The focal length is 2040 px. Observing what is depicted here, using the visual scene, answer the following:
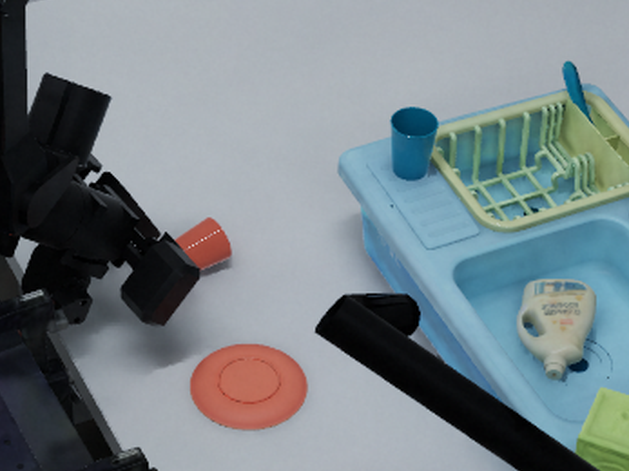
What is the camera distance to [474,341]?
1.619 metres

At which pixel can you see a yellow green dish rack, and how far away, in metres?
[609, 151], 1.793 metres

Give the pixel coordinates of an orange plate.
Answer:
(216, 383)

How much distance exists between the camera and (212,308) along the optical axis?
1.774m

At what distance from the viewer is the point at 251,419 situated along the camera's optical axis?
5.487 feet

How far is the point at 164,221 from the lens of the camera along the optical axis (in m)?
1.854

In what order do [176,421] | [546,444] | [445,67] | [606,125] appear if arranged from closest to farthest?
[546,444]
[176,421]
[606,125]
[445,67]

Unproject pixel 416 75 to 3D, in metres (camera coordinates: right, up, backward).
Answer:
(0.100, 0.159, -2.025)

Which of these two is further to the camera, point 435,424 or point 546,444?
point 435,424

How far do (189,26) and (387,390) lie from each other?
0.529m

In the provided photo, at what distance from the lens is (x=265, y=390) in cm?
169.4

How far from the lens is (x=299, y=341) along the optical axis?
1749mm

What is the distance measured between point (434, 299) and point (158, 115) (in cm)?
42.5

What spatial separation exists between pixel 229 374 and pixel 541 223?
291 mm

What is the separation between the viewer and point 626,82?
6.656 feet

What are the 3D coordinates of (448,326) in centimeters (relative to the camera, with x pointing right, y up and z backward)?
(10.9, -7.4, -165.0)

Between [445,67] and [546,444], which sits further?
[445,67]

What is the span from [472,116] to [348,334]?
3.155ft

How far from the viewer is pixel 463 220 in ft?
5.642
